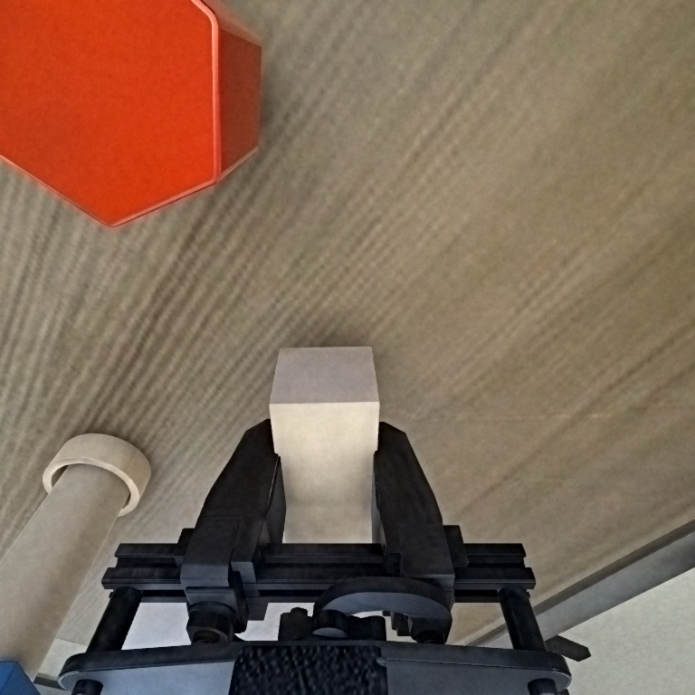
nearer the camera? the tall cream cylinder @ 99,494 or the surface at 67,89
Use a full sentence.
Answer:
When the tall cream cylinder @ 99,494 and the surface at 67,89 are compared by distance to the camera, the closer is the surface at 67,89.
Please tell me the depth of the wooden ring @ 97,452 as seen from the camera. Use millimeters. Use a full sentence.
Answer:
In camera coordinates, the wooden ring @ 97,452 has a depth of 189 millimetres.
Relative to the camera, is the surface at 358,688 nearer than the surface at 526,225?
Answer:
Yes
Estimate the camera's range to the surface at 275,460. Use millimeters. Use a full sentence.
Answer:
The camera sees the surface at 275,460 at a depth of 117 millimetres.
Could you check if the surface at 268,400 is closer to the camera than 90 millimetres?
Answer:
No
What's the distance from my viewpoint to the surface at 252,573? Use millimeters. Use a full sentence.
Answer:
The range from the camera to the surface at 252,573 is 94 millimetres.
